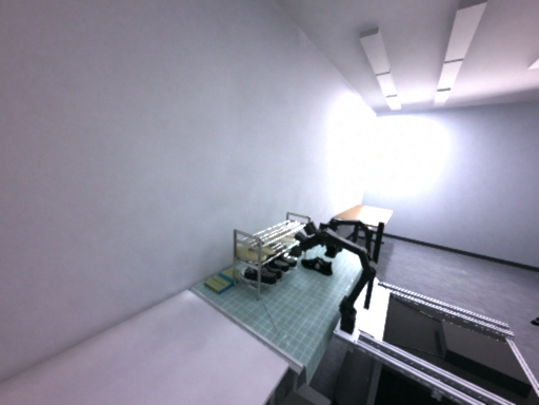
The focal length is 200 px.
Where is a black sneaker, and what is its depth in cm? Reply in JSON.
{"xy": [317, 267], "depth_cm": 158.3}
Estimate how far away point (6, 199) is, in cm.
66.8
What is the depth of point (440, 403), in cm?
95.0
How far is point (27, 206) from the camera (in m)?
0.706
